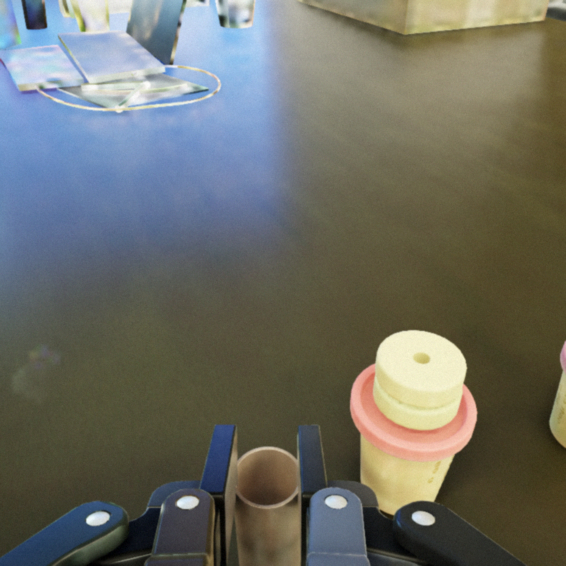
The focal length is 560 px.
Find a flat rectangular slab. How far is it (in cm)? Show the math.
Location: (51, 63)
Opposite edges: (7, 70), (72, 64)
Span in the image = √((72 − 7)² + (70 − 64)²) = 65 px
True span ≈ 9.6 cm
Distance = focal length × true span ÷ span in the image = 560 × 9.6 ÷ 65 = 82.7 cm
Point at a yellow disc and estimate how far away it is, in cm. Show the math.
Location: (402, 354)
Opposite edges: (376, 358), (464, 380)
Span in the image = √((464 − 376)² + (380 − 358)²) = 91 px
True span ≈ 3.6 cm
Distance = focal length × true span ÷ span in the image = 560 × 3.6 ÷ 91 = 22.2 cm
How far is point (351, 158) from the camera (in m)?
0.61
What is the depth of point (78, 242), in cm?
46.5
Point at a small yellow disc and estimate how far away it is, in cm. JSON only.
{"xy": [401, 410], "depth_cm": 22.6}
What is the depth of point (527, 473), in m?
0.28
